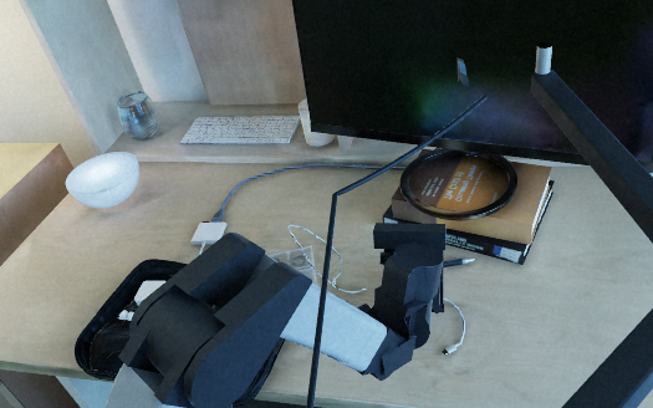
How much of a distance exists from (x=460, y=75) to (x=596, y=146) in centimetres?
15.5

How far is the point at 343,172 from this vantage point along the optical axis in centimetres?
119.0

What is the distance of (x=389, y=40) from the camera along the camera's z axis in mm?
866

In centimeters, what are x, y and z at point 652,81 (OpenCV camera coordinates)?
(42.4, -15.9, 71.8)

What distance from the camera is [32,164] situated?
4.966 feet

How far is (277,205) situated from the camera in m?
1.14

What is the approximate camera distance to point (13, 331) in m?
0.99

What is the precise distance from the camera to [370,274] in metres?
0.95

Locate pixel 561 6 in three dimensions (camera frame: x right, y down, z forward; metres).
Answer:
(0.307, -0.257, 0.724)

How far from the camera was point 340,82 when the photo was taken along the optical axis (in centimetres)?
95.1

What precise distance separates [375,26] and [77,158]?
130.9cm

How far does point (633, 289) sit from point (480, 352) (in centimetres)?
25.8

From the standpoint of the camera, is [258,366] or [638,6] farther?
[638,6]

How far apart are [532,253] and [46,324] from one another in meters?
0.83

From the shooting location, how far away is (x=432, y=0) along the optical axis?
31.57 inches

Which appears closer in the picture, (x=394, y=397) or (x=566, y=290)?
(x=394, y=397)

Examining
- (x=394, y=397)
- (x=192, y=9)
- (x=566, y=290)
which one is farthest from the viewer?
(x=192, y=9)
